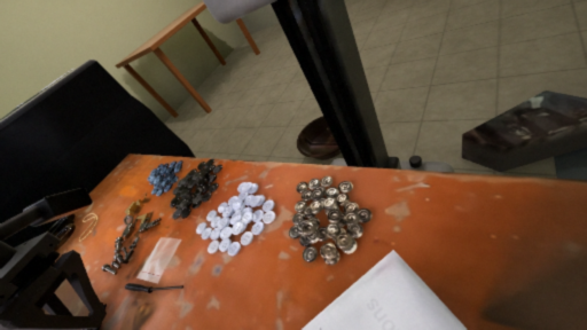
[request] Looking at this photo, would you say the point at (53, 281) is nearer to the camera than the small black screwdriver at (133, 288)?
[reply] yep
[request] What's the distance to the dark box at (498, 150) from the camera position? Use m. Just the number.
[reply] 0.861
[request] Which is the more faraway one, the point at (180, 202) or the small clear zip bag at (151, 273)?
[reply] point at (180, 202)
